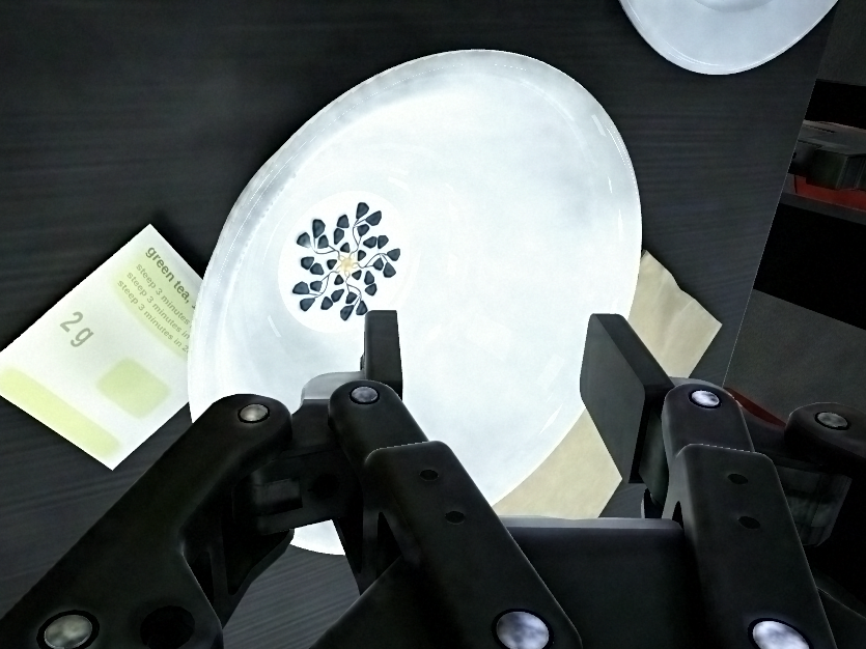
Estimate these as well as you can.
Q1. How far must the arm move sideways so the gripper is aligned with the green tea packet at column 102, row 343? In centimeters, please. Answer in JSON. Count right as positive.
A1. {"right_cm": -11}

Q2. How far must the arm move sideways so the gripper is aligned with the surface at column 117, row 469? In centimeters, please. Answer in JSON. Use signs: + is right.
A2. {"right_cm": -11}

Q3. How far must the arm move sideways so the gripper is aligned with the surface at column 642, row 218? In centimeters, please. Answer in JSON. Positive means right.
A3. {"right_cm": 10}

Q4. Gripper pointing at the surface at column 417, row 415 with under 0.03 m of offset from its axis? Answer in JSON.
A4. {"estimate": false}

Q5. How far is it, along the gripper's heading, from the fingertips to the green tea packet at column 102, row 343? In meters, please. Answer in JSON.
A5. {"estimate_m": 0.04}

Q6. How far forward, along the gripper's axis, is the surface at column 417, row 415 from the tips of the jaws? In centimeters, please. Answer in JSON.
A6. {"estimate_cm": 6}

